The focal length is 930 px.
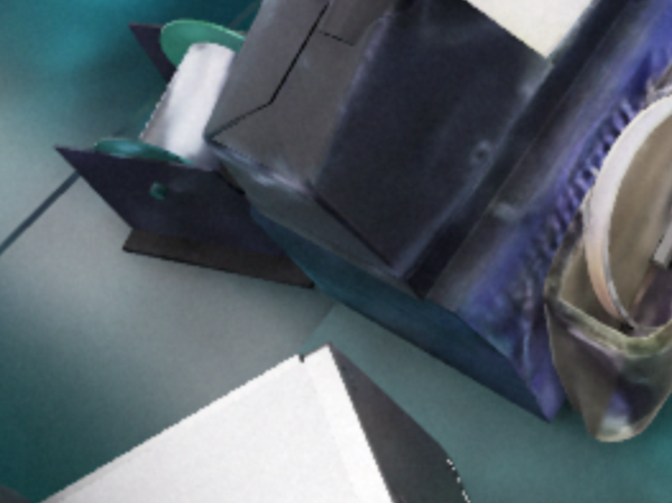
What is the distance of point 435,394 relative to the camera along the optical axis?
38.0cm

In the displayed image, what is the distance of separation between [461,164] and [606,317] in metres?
0.102

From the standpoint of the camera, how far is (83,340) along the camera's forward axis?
0.470 meters

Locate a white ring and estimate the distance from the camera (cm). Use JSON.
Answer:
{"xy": [609, 169], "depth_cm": 28.3}

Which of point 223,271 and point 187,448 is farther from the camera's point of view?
point 223,271

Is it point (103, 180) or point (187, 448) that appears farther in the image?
point (103, 180)

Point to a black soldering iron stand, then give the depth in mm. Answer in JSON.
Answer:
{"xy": [407, 82], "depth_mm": 270}

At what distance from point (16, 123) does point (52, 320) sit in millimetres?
142

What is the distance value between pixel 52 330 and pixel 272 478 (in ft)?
1.060

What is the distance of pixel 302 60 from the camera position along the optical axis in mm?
273

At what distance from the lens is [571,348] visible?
0.294 m

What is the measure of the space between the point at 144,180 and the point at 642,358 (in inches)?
9.17

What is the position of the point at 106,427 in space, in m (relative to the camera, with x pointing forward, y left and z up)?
(0.441, 0.098, -0.076)

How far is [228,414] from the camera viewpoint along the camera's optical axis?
191 mm

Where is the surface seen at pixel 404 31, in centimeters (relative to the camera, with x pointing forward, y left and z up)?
(26.8, -2.0, 6.4)

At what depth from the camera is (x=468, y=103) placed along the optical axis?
27.9 cm

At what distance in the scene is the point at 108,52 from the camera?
566mm

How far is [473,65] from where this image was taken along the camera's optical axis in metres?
0.279
